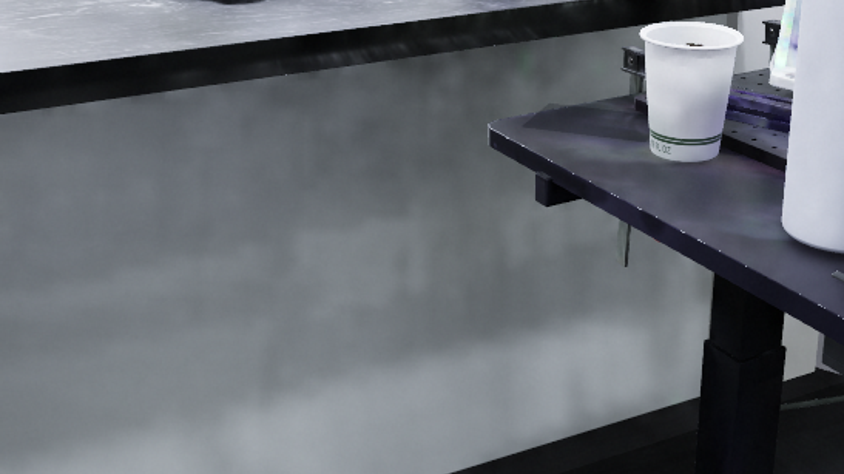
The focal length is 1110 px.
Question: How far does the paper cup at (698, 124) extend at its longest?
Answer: End to end, the paper cup at (698, 124) spans about 132 millimetres.

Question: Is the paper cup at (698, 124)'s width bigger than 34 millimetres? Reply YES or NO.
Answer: YES

